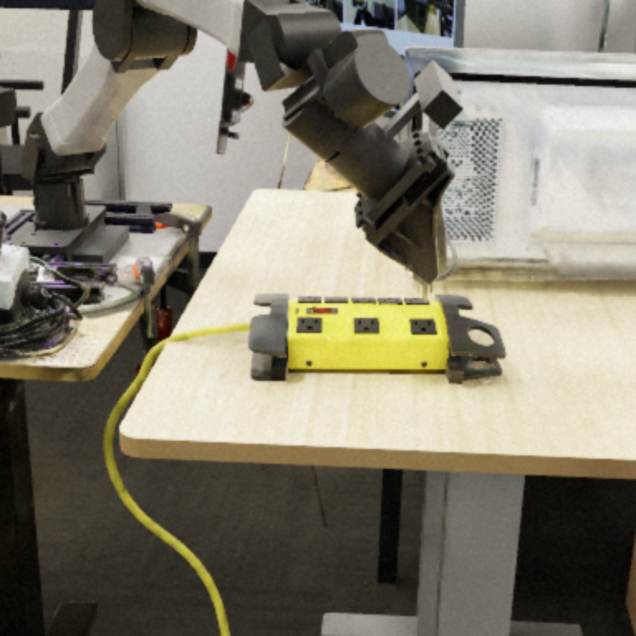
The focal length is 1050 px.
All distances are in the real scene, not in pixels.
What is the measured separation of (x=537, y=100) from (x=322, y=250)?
369 millimetres

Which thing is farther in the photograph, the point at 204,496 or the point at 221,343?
the point at 204,496

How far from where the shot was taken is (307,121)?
0.918 meters

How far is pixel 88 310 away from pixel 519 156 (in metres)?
0.530

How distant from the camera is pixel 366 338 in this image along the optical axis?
1.033m

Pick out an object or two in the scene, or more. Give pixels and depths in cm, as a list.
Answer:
- yellow power strip (419, 340): 103.3 cm

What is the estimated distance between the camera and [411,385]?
1.021 m

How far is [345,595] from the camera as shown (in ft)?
7.005

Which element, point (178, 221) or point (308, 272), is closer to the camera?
point (308, 272)

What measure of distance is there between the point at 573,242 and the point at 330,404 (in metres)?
0.458

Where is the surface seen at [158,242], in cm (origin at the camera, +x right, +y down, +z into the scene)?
(-21.8, -10.3, 146.5)

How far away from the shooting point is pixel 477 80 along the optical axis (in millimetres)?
1214

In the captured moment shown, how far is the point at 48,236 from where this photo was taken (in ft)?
4.407

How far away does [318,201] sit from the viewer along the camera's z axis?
1698 millimetres

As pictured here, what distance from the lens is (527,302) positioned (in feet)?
4.120

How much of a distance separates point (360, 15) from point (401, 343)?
4.890 ft

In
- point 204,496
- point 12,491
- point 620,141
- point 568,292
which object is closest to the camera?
point 620,141

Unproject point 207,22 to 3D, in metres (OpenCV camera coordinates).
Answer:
(-0.102, -0.277, 1.008)
